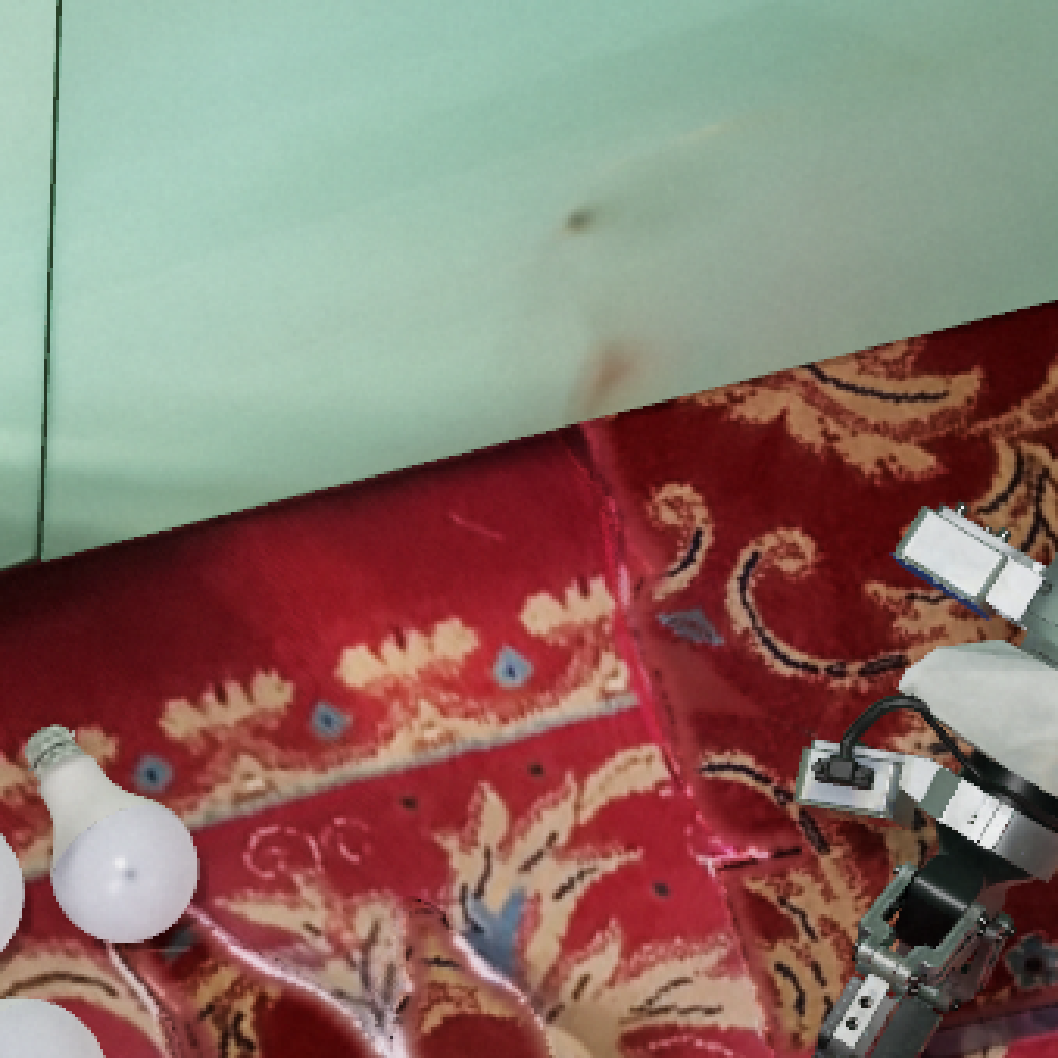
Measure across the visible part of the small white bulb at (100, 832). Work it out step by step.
Real size ≈ 5.2 cm
Opposite edges: (53, 842), (177, 816)
Size in the image = sqrt((177 - 53)^2 + (842 - 816)^2) = 127 px
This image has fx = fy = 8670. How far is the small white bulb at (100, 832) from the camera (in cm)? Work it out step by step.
Depth = focal length * real size / size in the image = 8670 * 5.2 / 127 = 355.0 cm
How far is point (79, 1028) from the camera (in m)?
3.499
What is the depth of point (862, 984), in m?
3.405
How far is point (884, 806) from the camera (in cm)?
345.2
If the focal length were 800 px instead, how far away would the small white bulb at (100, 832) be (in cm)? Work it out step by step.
Depth = focal length * real size / size in the image = 800 * 5.2 / 127 = 32.8 cm
